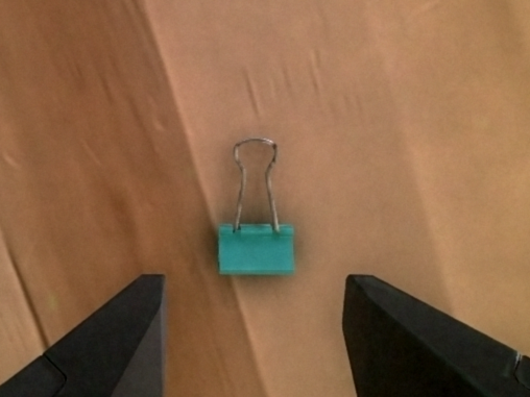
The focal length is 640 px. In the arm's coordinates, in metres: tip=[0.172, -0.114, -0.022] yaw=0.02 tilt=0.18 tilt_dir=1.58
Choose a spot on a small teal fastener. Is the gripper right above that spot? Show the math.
Small teal fastener: pixel (269, 247)
Going straight down, the gripper lands at: (244, 272)
Gap right in the picture ≈ 0.005 m
Gap up in the picture ≈ 0.005 m
Picture right, in the arm's axes = (cos(yaw), sin(yaw)) = (cos(0.02), sin(0.02)) = (1.000, 0.020)
Picture up, in the arm's axes = (-sin(yaw), cos(yaw)) = (-0.020, 1.000)
Move = gap right · picture right + gap up · picture up = 0.005 · (1.000, 0.020) + 0.005 · (-0.020, 1.000) = (0.005, 0.005) m
Target = tip + move = (0.172, -0.114) + (0.005, 0.005) = (0.177, -0.109) m
Length of the move = √(0.005² + 0.005²) = 0.007 m
Lined up (within 0.02 m)? 0.007 < 0.02, so yes
